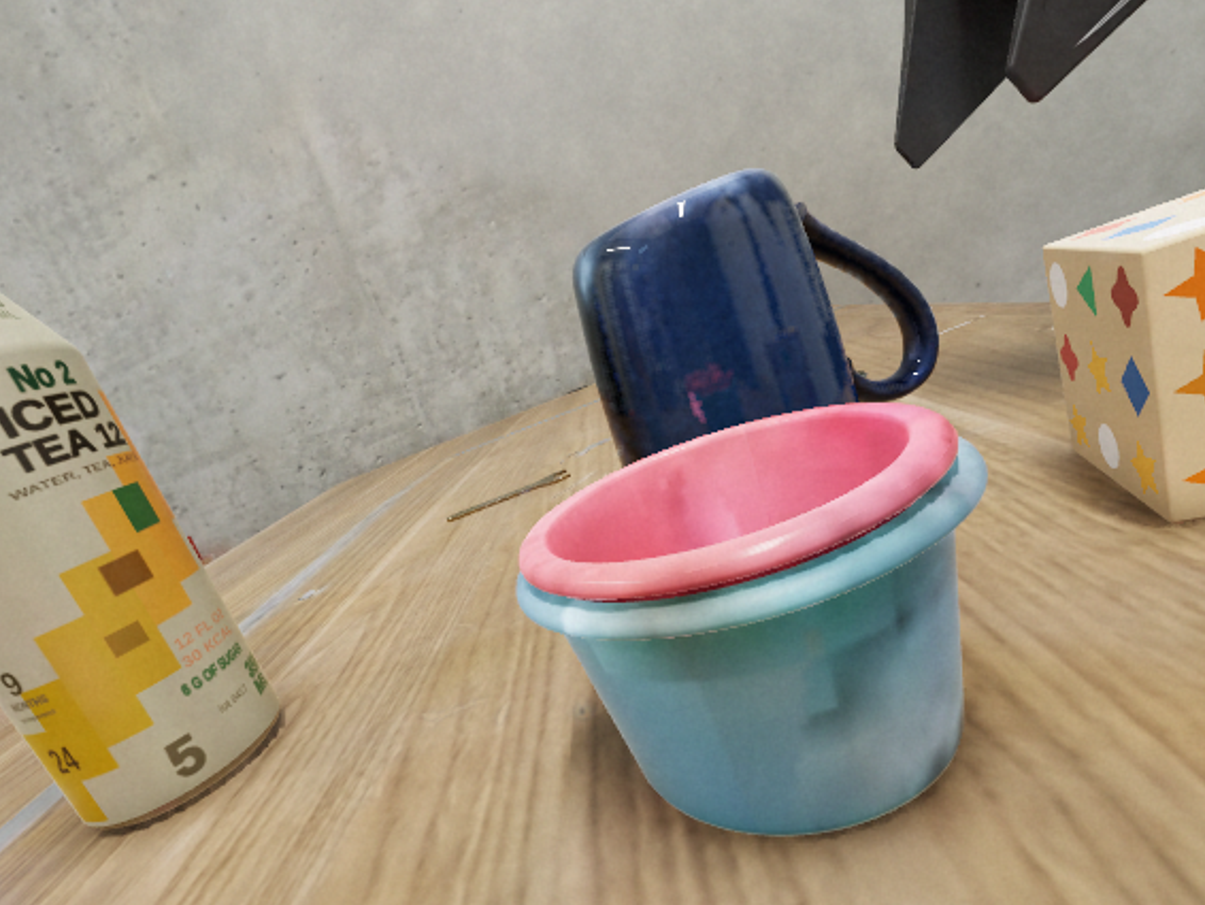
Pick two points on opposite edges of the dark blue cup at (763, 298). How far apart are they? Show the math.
Real size ~ 11.0 cm
Opposite edges: (585, 342), (896, 266)
Size in pixels = sqrt((896 - 585)**2 + (342 - 266)**2) = 320 px
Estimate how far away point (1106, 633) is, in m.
0.114
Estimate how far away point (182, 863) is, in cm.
16.1
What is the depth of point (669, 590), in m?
0.081
